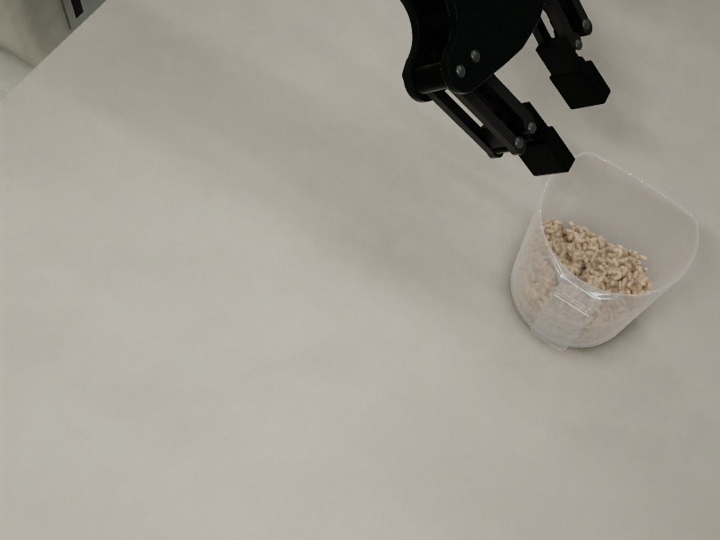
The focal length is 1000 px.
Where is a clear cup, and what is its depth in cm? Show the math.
Position in the image: (539, 292)
Edge pixels: (543, 340), (645, 181)
Size in pixels = sqrt((645 - 543)**2 + (340 - 181)**2) = 189 px
Actual size ~ 8.3 cm
Distance = focal length * actual size / size in pixels = 1000 * 8.3 / 189 = 43.9 cm
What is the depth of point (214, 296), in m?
0.47
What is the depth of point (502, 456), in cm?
45.9
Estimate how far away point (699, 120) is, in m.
0.54
